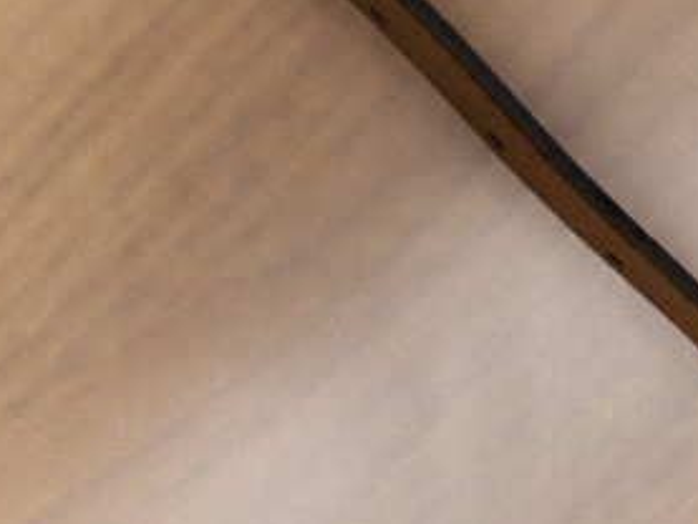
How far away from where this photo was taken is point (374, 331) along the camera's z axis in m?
0.21

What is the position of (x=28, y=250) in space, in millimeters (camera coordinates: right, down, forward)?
(-51, -2, 215)

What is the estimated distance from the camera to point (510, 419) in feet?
0.70

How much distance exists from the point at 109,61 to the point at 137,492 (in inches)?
2.73

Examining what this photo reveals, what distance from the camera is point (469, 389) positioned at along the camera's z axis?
0.699ft

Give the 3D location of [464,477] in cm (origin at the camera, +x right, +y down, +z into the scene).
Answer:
(1.9, 3.5, 21.5)

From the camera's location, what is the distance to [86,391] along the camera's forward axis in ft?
0.71

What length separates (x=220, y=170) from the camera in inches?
8.29

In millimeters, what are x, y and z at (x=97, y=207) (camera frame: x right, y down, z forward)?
(-40, -8, 213)

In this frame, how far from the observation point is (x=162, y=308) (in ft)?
0.70

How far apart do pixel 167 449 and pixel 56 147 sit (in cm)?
5.1

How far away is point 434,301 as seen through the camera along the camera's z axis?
21.1 centimetres

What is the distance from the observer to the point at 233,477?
0.22 metres

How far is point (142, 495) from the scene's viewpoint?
22.0 centimetres
